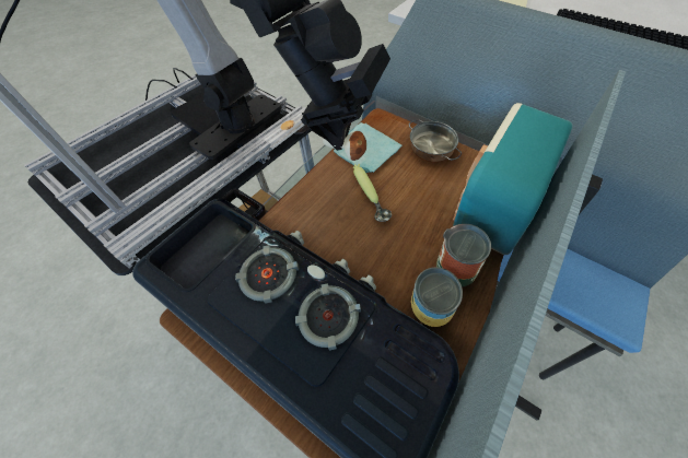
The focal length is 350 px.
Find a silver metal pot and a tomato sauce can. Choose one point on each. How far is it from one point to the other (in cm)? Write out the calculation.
Silver metal pot: at (430, 145), depth ≈ 73.5 cm
Tomato sauce can: at (467, 263), depth ≈ 47.5 cm
Difference in the image plane ≈ 19.0 cm
Depth difference = 73.5 − 47.5 = 26.0 cm
Total distance = √(difference in the image plane² + depth difference²) = √(19.0² + 26.0²) = 32.2 cm
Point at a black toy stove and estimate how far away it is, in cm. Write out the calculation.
Location: (223, 293)
Opposite edges: (186, 220), (436, 435)
Apparent span = √((436 − 186)² + (435 − 220)²) = 330 px
Actual span ≈ 47.3 cm
Depth = focal length × actual span / apparent span = 350 × 47.3 / 330 = 50.2 cm
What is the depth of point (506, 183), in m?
0.476
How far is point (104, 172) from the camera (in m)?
0.670
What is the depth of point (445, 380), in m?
0.418
